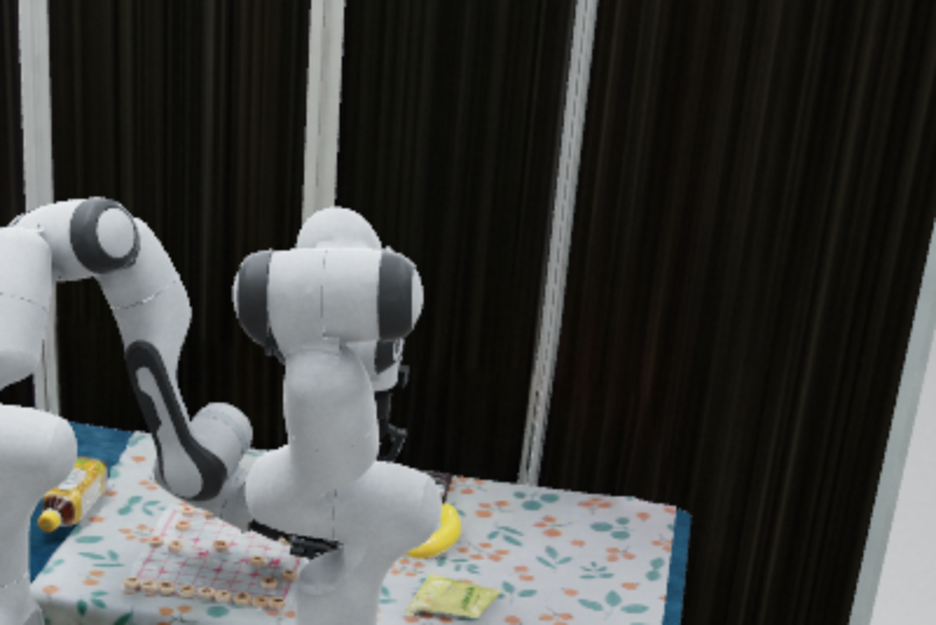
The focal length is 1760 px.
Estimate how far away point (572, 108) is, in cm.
290.3
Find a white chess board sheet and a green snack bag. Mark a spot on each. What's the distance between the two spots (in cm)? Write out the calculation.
White chess board sheet: at (223, 572), depth ≈ 277.5 cm
Green snack bag: at (457, 598), depth ≈ 269.6 cm
Difference across the image ≈ 36.7 cm
Depth difference = 277.5 - 269.6 = 7.9 cm
Total distance = √(difference across the image² + depth difference²) = √(36.7² + 7.9²) = 37.5 cm
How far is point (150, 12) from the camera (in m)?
2.96
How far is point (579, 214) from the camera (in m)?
2.98
